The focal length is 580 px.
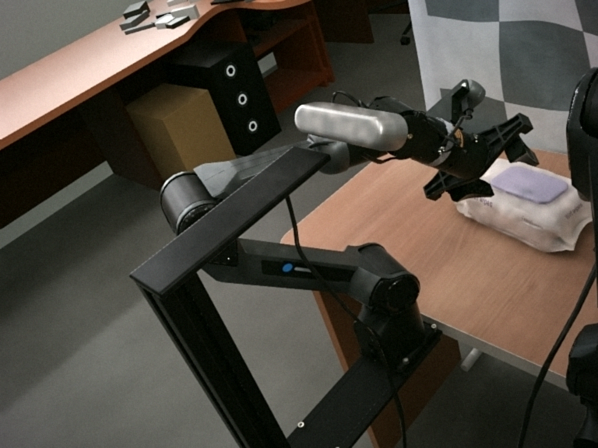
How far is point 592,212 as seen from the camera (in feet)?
1.39

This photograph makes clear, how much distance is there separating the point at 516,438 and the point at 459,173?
987 mm

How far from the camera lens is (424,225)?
102.7cm

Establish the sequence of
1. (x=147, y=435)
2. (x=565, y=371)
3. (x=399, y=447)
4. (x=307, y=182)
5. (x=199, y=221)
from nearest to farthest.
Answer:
(x=199, y=221), (x=565, y=371), (x=399, y=447), (x=147, y=435), (x=307, y=182)

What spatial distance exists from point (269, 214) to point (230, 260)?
1.97m

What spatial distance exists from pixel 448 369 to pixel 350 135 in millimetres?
1391

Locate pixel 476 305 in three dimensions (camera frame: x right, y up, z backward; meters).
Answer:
(0.261, -0.119, -0.849)

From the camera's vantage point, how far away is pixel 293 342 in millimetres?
1924

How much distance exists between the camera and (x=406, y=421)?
60.42 inches

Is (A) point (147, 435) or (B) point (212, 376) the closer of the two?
(B) point (212, 376)

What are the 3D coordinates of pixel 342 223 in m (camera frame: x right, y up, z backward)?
(0.082, 0.001, -1.104)

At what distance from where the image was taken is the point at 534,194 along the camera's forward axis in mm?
892

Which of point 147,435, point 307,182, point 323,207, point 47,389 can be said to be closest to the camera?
point 323,207

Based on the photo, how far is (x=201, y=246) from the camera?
0.37 meters

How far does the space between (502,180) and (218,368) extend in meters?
0.69

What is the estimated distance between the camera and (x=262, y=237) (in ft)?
8.05

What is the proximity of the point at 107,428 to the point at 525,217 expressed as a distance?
153.1 centimetres

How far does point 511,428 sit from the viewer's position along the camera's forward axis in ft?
4.82

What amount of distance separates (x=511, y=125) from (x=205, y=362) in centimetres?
50.7

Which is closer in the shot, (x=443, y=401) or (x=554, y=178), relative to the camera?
(x=554, y=178)

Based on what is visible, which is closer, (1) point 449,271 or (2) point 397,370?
(2) point 397,370

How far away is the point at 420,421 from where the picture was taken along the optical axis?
5.119 ft

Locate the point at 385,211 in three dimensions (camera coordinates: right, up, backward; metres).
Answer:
(0.163, 0.024, -1.095)
